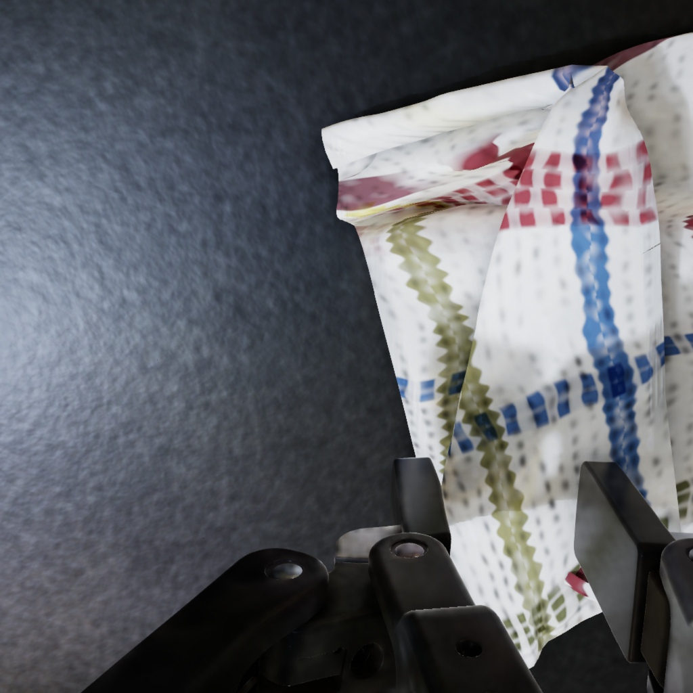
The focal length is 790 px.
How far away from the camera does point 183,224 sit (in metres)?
0.20

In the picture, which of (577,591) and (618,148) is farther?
(577,591)

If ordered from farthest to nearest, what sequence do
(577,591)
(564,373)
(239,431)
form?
1. (239,431)
2. (577,591)
3. (564,373)

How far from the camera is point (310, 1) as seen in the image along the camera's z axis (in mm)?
186

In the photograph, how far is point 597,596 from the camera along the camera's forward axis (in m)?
0.15

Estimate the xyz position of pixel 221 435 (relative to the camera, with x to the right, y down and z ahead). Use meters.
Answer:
(-0.033, 0.024, 0.211)

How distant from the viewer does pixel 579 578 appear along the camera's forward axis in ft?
0.60

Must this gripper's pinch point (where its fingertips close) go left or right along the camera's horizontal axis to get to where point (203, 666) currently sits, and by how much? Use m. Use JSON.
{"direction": "left", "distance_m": 0.049}

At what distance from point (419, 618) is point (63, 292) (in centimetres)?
14.1

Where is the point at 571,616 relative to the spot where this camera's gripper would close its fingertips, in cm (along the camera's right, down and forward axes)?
(2.2, 3.2, 2.4)

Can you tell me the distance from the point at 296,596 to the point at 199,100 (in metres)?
0.13

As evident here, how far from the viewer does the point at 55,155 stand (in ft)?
0.63

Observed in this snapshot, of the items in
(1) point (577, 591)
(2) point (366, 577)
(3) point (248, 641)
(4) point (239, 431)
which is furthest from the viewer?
(4) point (239, 431)

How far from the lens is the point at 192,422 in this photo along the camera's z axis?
0.21 metres

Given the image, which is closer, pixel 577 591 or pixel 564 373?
pixel 564 373

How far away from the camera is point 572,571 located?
0.602ft

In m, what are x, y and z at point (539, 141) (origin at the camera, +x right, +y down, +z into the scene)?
(0.036, -0.038, 0.148)

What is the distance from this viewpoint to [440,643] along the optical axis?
9.0cm

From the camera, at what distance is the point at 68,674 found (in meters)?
0.23

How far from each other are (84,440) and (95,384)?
0.02 meters

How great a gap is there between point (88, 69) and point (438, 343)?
0.11m

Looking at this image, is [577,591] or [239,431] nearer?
[577,591]

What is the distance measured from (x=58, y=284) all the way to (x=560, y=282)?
12.5cm

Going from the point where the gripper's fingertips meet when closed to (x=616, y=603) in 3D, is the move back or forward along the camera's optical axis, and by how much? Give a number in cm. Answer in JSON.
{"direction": "back", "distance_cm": 2.8}

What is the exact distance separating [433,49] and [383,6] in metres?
0.01

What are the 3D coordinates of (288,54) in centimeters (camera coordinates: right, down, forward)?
(-1.4, -7.0, 18.9)

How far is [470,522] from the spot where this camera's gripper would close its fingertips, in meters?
0.01
